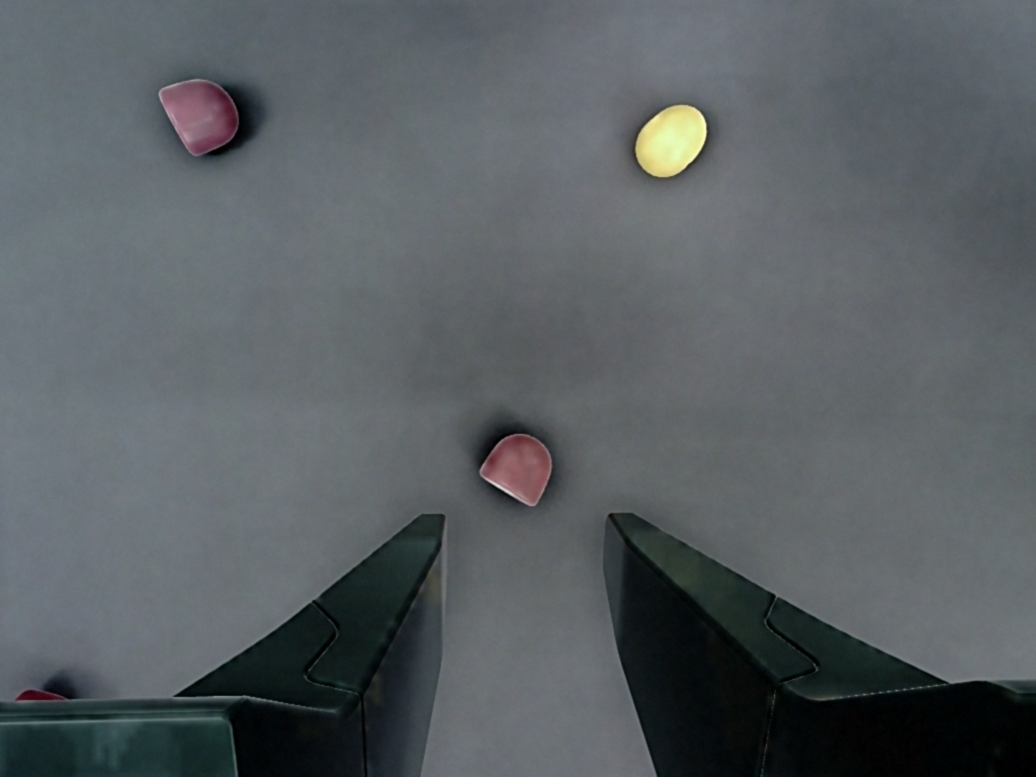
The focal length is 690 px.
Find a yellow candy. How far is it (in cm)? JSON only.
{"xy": [665, 131], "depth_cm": 13.5}
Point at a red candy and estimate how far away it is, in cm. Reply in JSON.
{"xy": [528, 470], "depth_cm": 13.1}
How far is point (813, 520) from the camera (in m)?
0.15
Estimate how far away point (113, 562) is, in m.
0.14
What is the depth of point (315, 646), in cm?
6.4
